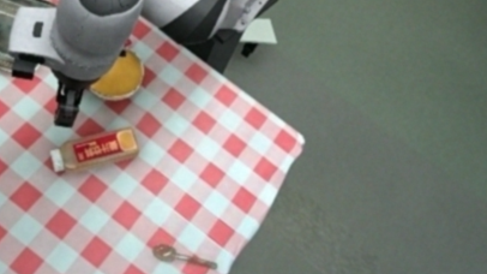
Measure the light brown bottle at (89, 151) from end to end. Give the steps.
Physical size ≈ 13.5 cm
Edges: (62, 158), (136, 141)
Size in the image = √((136 − 62)² + (158 − 141)²) = 76 px
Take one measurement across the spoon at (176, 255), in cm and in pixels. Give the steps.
Physical size ≈ 12.2 cm
Edges: (153, 250), (217, 266)
Size in the image = √((217 − 153)² + (266 − 250)²) = 66 px
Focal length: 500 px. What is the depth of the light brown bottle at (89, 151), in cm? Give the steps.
Distance = focal length × physical size ÷ size in the image = 500 × 13.5 ÷ 76 = 88.8 cm
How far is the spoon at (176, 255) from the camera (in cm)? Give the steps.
Distance = focal length × physical size ÷ size in the image = 500 × 12.2 ÷ 66 = 92.4 cm
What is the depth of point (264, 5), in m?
1.21
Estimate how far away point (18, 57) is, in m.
0.61
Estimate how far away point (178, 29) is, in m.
0.61
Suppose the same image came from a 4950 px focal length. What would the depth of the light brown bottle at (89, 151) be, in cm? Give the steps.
Distance = focal length × physical size ÷ size in the image = 4950 × 13.5 ÷ 76 = 879.3 cm
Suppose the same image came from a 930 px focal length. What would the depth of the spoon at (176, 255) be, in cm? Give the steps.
Distance = focal length × physical size ÷ size in the image = 930 × 12.2 ÷ 66 = 171.9 cm
